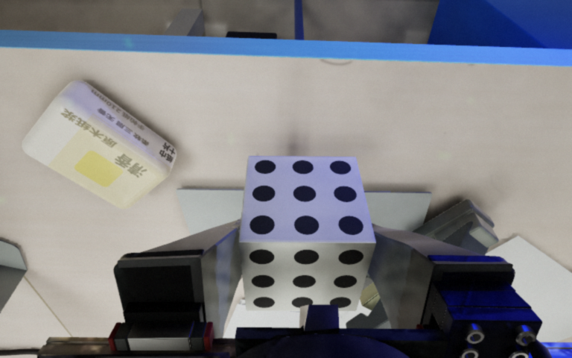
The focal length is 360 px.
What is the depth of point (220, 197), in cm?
25.5
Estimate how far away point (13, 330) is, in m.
0.41
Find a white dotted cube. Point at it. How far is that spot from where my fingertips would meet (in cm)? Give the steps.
Where the fingertips would meet: pixel (303, 222), depth: about 19.0 cm
White dotted cube: pixel (303, 250), depth: about 15.1 cm
Ahead = object depth - fingertip depth = 15.1 - 19.0 = -3.9 cm
Right of the fingertips: about -0.2 cm
Down from the fingertips: about 0.7 cm
Total distance = sqrt(ahead^2 + right^2 + down^2) = sqrt((-3.9)^2 + (-0.2)^2 + 0.7^2) = 4.0 cm
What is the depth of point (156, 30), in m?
0.93
